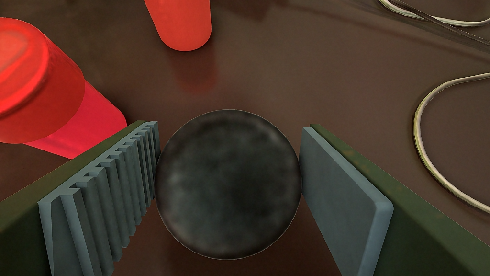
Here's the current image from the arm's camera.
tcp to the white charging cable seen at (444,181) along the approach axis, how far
6.1 centimetres
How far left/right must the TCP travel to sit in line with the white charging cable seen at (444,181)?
15.6 centimetres to the right
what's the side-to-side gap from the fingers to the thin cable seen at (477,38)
22.4 centimetres to the right
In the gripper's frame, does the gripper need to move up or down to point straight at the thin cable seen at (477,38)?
up
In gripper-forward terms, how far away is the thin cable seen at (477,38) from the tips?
13.7 centimetres
